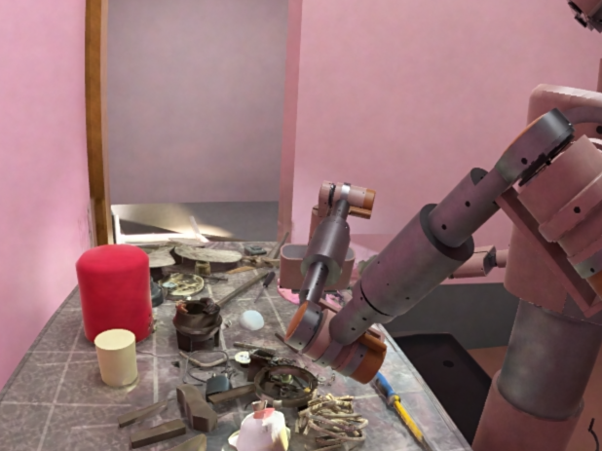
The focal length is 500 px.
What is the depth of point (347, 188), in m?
0.854
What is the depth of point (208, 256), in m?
1.430
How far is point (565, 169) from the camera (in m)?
0.319
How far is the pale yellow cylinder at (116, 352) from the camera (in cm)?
94.6
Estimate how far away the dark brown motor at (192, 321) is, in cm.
104.3
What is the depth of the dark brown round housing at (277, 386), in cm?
85.7
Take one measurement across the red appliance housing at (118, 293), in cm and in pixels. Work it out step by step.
Real size: about 15.2 cm
Edges: (79, 297), (150, 291)
Apparent size = sqrt((150 - 79)^2 + (297 - 291)^2) = 71 px
